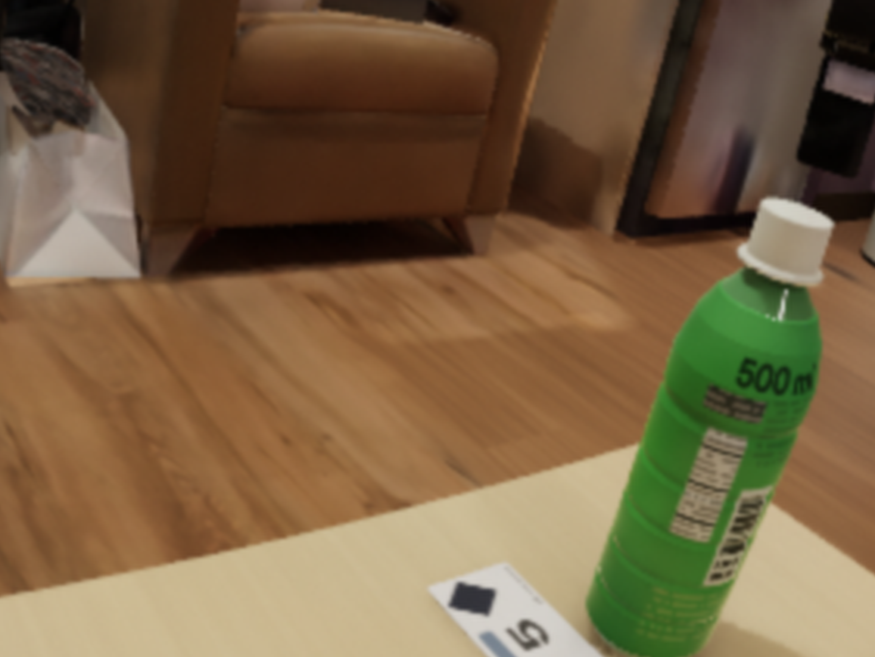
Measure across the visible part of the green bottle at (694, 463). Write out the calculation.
Real span: about 6.0 cm
Edge pixels: (638, 443), (774, 493)
Span in the image = sqrt((774 - 638)^2 + (493 - 443)^2) = 145 px
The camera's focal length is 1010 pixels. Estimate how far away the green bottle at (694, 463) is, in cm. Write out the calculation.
Distance = focal length * real span / span in the image = 1010 * 6.0 / 145 = 41.8 cm
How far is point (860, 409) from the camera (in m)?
1.79
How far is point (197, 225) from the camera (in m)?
1.63
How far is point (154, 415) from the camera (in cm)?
124.9
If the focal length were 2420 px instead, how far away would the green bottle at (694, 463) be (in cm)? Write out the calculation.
Distance = focal length * real span / span in the image = 2420 * 6.0 / 145 = 100.1 cm
